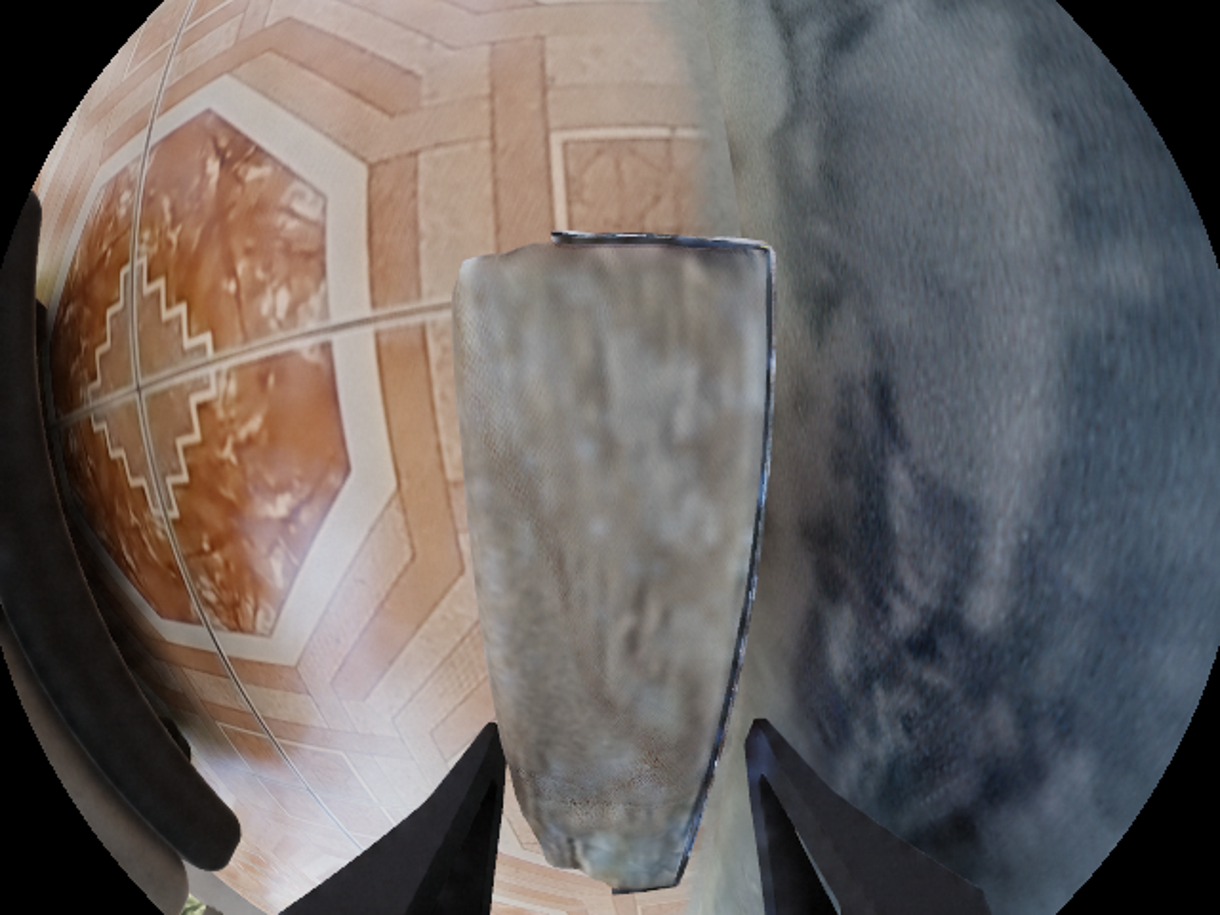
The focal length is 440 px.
(1) What width must the gripper clear to close on the grey block in cm? Leave out the unit.
Solution: 4.6
